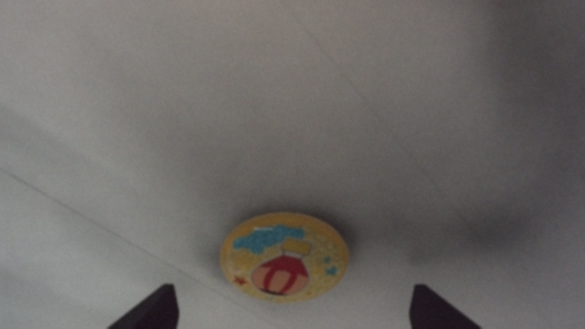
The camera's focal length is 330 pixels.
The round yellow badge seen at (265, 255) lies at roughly 10cm from the camera.
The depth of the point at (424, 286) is 10cm.
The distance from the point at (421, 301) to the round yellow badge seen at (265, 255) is 5cm.
